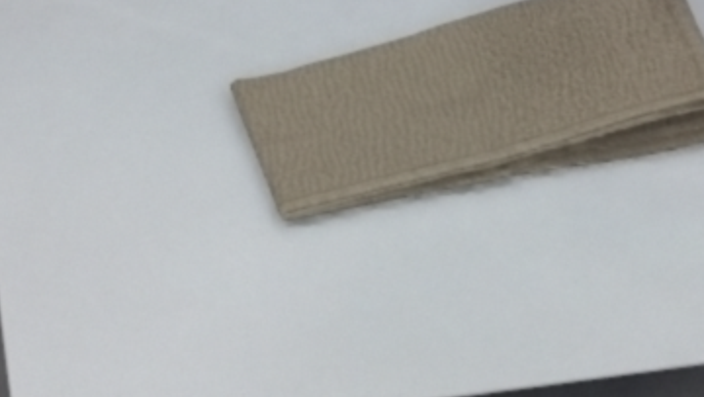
The scene depth at the point at [192, 0] is 2.53 m.
distance from the point at [683, 257] to the folded brown towel seen at [309, 149] is roughly 0.32 m
Along the camera's viewing axis, the folded brown towel seen at [309, 149] is 2.36 m out.
From the point at [556, 196] to the point at [642, 34] it is 0.18 m.
The point at [347, 292] sits 2.26 m from the camera.
The point at [556, 196] has a depth from the camera of 2.34 m.
The Euclidean distance from the point at [347, 292] to the point at [192, 0] measures 0.39 m.
